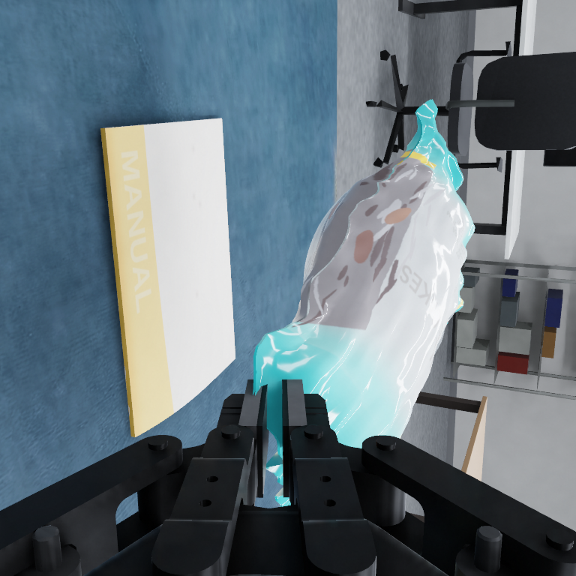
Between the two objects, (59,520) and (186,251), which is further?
(186,251)

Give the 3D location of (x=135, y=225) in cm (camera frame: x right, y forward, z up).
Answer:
(-10.0, 41.3, 4.1)

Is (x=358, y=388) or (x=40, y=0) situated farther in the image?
(x=40, y=0)

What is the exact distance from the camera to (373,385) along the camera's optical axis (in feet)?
0.836

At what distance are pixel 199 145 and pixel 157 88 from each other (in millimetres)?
59

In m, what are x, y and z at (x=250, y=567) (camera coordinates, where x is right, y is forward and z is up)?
(-0.007, 0.117, -0.052)

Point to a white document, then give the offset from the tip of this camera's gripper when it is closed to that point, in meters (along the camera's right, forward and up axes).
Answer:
[174,219], offset (-0.078, 0.250, 0.091)

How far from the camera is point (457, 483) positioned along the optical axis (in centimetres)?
14.3

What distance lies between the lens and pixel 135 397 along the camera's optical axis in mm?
432

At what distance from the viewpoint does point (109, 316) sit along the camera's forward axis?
407 mm

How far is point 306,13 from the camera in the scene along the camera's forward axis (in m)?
0.651

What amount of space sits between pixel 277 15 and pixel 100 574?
1.854ft

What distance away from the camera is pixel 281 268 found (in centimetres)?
65.2

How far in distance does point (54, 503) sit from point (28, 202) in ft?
0.782

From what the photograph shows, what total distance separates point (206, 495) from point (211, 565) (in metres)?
0.025

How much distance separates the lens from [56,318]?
36.3cm

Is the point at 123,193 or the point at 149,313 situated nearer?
the point at 123,193

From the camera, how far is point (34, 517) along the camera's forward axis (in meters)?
0.130
